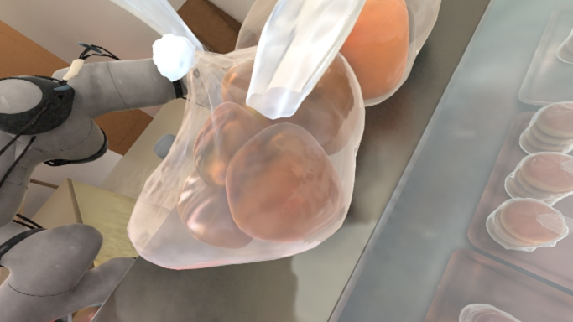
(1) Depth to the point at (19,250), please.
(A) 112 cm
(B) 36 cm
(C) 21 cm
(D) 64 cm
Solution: B
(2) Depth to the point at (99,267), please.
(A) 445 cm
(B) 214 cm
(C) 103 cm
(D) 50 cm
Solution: D
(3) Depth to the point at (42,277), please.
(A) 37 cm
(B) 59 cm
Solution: A
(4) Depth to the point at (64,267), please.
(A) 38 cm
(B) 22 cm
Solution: A
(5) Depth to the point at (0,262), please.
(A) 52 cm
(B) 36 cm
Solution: B
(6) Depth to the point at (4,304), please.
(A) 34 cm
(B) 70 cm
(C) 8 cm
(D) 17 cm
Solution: A
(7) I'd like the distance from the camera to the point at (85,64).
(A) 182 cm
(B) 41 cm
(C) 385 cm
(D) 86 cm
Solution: B
